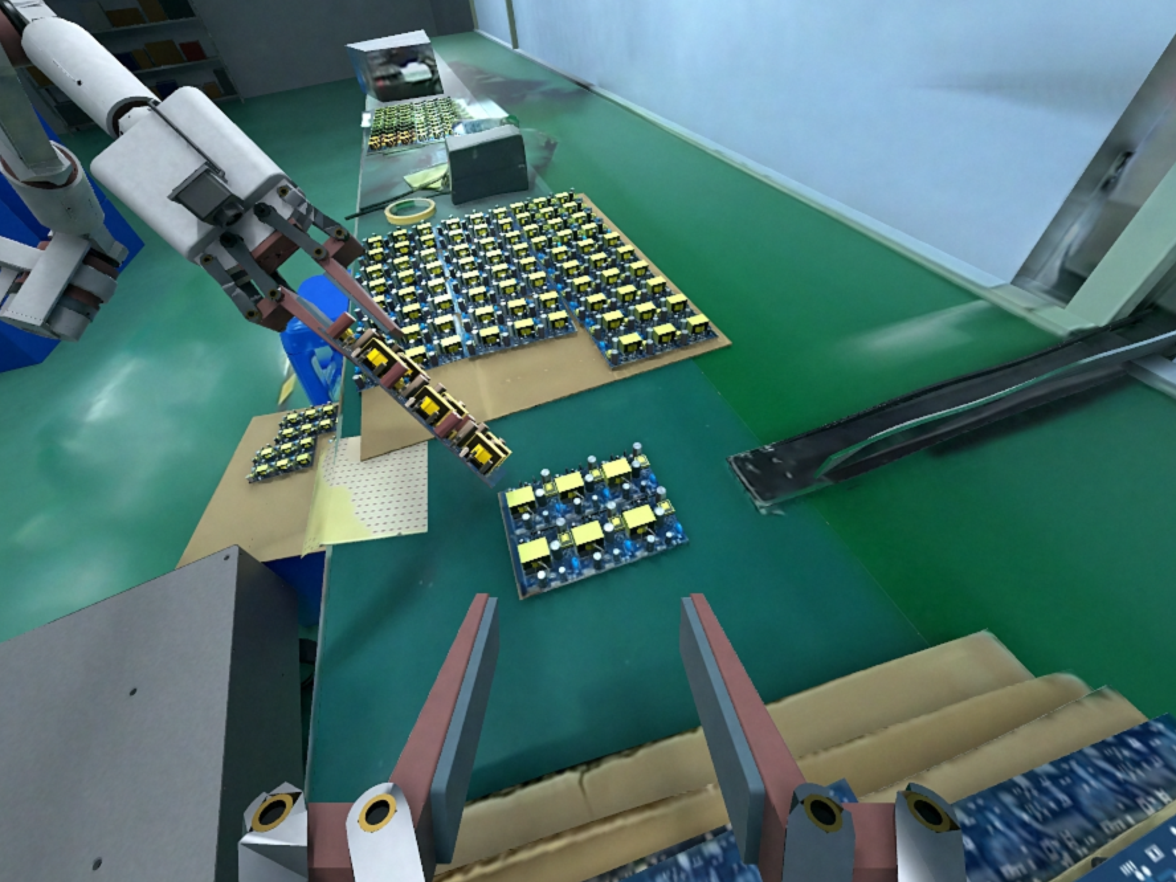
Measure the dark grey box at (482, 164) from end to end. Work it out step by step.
Physical size ≈ 15.0 cm
Edge pixels: (449, 171), (525, 156)
Apparent size = √((525 − 449)² + (171 − 156)²) = 77 px
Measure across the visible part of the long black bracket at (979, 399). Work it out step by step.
Physical size ≈ 4.8 cm
Edge pixels: (970, 373), (988, 423)
Apparent size = √((988 − 970)² + (423 − 373)²) = 53 px
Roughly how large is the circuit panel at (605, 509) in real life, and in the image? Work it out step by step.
Physical size ≈ 13.4 cm
Edge pixels: (507, 542), (665, 489)
Apparent size = √((665 − 507)² + (542 − 489)²) = 167 px
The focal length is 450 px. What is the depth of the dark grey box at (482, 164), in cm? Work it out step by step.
Distance = focal length × physical size ÷ apparent size = 450 × 15.0 ÷ 77 = 87.7 cm
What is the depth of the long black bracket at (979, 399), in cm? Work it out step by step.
Distance = focal length × physical size ÷ apparent size = 450 × 4.8 ÷ 53 = 40.8 cm
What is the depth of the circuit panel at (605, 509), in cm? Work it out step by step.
Distance = focal length × physical size ÷ apparent size = 450 × 13.4 ÷ 167 = 36.1 cm
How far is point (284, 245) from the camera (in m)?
0.303
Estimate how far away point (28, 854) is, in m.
0.517
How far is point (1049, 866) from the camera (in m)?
0.155
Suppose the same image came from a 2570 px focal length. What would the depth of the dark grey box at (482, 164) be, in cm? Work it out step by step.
Distance = focal length × physical size ÷ apparent size = 2570 × 15.0 ÷ 77 = 500.6 cm
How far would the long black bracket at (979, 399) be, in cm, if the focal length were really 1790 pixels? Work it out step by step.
Distance = focal length × physical size ÷ apparent size = 1790 × 4.8 ÷ 53 = 162.1 cm
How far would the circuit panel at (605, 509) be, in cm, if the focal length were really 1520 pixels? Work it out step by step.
Distance = focal length × physical size ÷ apparent size = 1520 × 13.4 ÷ 167 = 122.0 cm
